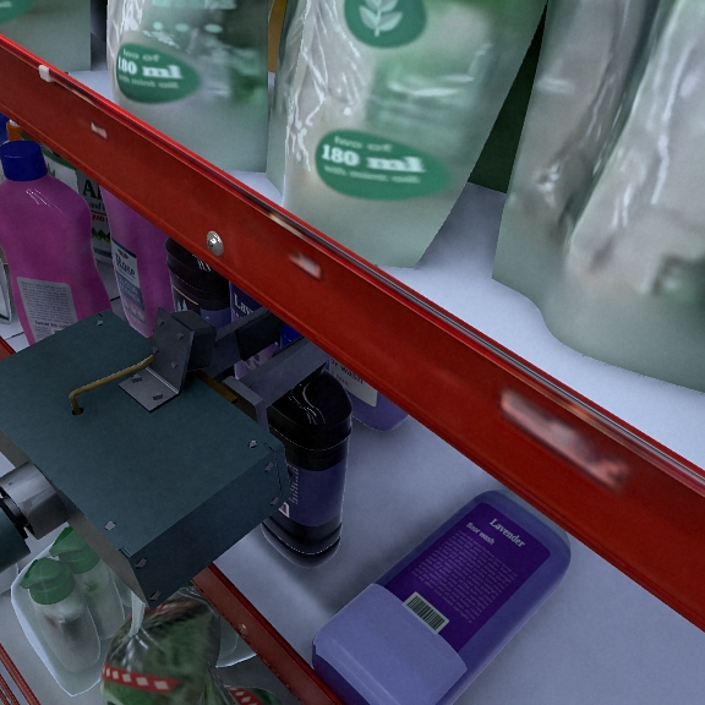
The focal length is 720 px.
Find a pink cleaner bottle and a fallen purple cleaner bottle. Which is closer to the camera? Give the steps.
Pink cleaner bottle: pixel (15, 213), depth ~ 57.2 cm
Fallen purple cleaner bottle: pixel (469, 570), depth ~ 49.9 cm
Depths: 49.9 < 57.2
Answer: fallen purple cleaner bottle
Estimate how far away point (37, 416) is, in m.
0.344
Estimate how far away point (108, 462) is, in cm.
32.6
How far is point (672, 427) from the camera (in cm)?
23.4
